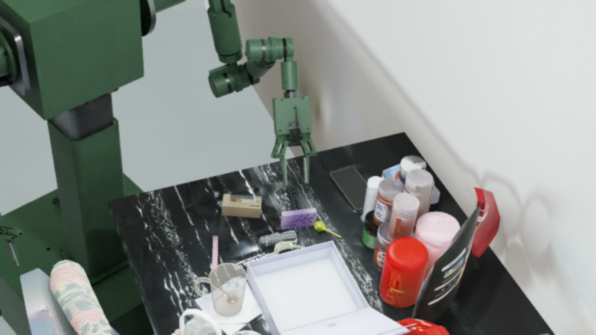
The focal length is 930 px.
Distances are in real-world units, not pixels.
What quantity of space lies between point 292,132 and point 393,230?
1.234 feet

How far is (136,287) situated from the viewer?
277.8 cm

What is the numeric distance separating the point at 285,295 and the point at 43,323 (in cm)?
56.6

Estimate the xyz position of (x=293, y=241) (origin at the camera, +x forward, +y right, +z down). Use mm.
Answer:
(2348, -11, 187)

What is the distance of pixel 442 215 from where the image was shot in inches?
88.23

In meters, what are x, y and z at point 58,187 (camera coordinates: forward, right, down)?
(2.650, -0.681, 0.056)

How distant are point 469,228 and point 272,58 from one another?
26.66 inches

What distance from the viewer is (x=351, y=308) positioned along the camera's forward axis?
222.1 cm

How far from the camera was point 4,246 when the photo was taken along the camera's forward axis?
2.865m

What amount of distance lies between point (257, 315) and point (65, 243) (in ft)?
3.113

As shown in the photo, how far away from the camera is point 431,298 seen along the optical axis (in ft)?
6.849

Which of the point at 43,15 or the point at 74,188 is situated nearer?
the point at 43,15

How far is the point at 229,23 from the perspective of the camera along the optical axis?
2513 millimetres

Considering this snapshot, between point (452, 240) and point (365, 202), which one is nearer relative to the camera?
point (452, 240)

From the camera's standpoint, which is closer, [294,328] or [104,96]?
[294,328]

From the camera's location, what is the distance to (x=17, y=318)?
284.7 cm

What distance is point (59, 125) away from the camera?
96.92 inches
